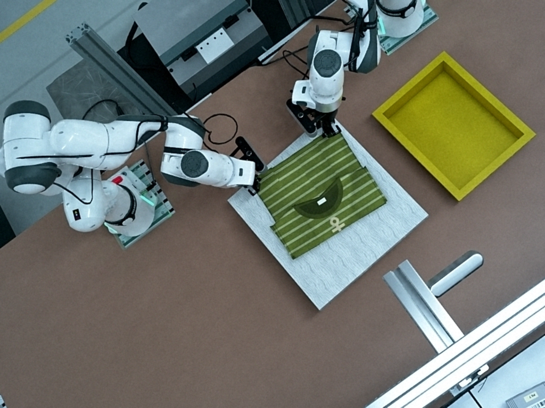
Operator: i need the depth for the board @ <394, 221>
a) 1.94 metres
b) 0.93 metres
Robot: a) 1.94 metres
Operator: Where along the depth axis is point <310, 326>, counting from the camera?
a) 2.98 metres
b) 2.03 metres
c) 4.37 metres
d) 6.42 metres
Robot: b) 2.03 metres
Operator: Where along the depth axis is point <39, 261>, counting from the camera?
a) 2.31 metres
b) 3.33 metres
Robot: a) 2.31 metres
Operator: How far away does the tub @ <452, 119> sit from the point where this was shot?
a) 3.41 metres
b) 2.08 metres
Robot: b) 2.08 metres
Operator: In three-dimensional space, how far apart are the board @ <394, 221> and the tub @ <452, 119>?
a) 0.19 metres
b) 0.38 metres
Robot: b) 0.38 metres
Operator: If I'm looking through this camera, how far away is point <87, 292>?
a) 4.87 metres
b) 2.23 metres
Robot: b) 2.23 metres
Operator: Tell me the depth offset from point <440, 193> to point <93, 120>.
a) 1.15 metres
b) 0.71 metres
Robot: b) 0.71 metres
